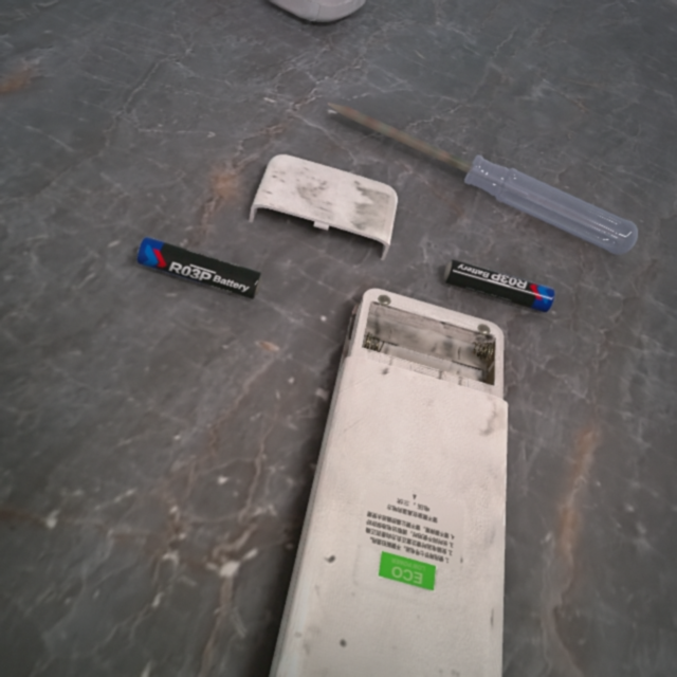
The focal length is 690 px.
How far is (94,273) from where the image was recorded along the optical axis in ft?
0.77

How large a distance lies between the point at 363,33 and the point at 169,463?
27.9 centimetres

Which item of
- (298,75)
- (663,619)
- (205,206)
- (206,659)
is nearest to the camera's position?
(206,659)

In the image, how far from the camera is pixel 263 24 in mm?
360

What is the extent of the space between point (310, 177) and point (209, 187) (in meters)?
0.04

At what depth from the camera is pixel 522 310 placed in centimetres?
27.1

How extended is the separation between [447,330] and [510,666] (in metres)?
0.11

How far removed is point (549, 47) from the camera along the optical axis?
0.42m

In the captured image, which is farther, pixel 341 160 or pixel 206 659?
pixel 341 160

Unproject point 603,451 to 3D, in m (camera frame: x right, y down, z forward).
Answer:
(0.091, 0.039, 0.238)

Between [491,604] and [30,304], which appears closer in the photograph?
[491,604]

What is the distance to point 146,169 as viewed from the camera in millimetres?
272

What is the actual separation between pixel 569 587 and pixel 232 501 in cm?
10.3

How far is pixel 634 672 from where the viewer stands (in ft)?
0.63

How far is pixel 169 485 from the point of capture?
0.20 metres

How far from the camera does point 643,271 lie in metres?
0.30

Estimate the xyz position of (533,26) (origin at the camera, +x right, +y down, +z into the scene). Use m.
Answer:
(0.123, -0.197, 0.435)
